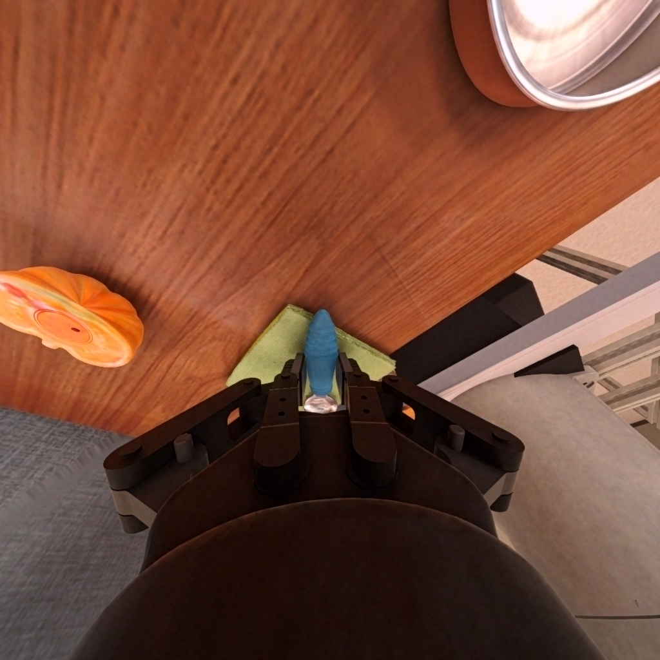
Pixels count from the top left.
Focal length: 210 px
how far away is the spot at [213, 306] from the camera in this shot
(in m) about 0.14 metres
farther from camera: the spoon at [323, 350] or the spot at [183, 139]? the spoon at [323, 350]
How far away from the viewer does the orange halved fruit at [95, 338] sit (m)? about 0.11 metres
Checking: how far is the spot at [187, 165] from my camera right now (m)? about 0.09 metres
